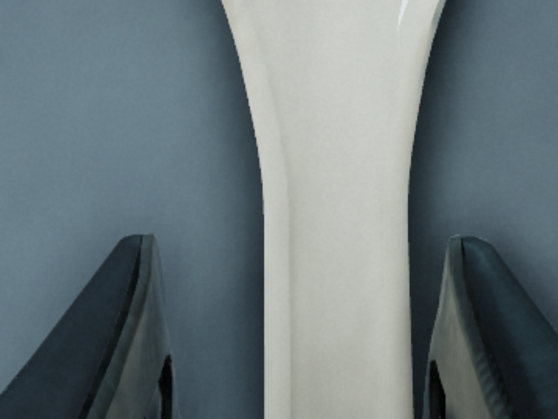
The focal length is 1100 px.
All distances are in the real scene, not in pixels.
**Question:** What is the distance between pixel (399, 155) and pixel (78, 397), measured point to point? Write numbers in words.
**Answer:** Forty-five millimetres

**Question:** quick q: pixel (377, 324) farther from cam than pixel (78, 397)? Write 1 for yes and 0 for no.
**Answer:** 1

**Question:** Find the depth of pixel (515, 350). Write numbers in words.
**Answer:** Eighty-nine millimetres

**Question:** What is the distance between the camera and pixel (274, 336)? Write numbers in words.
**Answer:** One hundred seven millimetres

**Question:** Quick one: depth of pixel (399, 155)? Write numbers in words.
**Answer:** One hundred twelve millimetres

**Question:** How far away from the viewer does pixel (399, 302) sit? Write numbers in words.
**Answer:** One hundred nine millimetres

